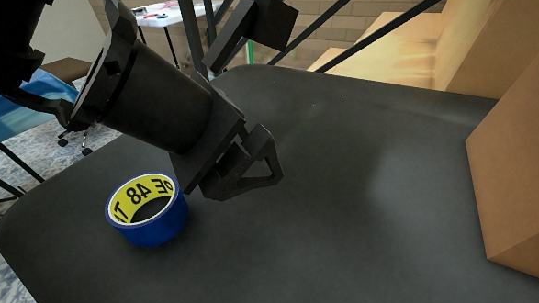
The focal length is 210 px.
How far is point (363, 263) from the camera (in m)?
0.238
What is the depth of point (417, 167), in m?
0.333
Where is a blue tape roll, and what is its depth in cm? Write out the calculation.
Location: (122, 206)
Edges: (130, 178), (163, 243)
Size in the image = √((163 - 130)² + (243 - 178)²) = 73 px
Real size ≈ 10.0 cm
Distance from the camera = focal length · real size / size in the image = 210 · 10.0 / 73 = 28.8 cm
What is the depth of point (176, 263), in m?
0.252
